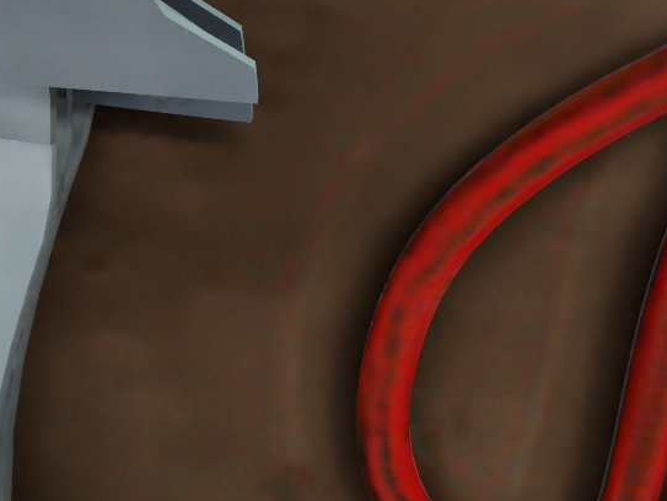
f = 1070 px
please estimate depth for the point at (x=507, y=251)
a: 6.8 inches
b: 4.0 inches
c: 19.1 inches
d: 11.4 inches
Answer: a
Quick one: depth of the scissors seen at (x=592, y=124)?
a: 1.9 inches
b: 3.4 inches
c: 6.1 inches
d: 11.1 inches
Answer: c
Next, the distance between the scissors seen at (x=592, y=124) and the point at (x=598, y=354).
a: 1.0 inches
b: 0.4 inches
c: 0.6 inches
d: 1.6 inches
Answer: d
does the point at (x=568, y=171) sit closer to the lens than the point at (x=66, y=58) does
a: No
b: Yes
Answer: a
